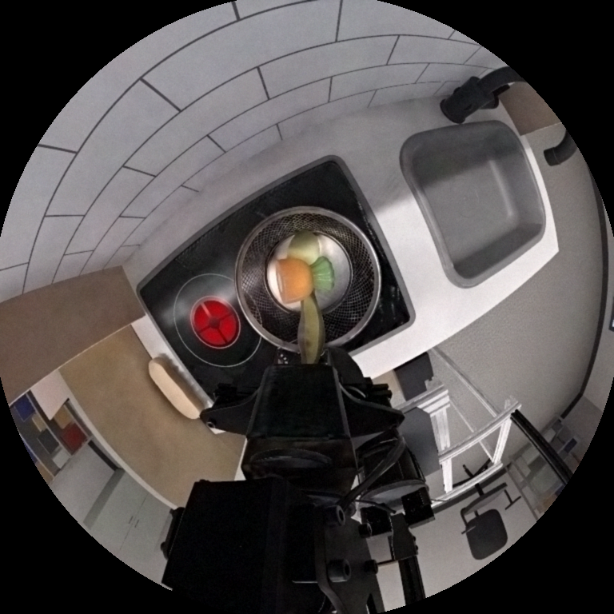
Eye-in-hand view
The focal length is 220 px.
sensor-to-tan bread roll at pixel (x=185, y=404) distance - 9.1 in
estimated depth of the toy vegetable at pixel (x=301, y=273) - 6.4 in
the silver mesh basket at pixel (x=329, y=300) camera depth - 8.1 in
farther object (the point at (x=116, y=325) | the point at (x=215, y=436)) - The point at (x=215, y=436)
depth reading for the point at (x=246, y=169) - 7.0 in
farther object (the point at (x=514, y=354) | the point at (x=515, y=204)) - The point at (x=514, y=354)
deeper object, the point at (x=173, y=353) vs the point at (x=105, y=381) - The point at (x=173, y=353)
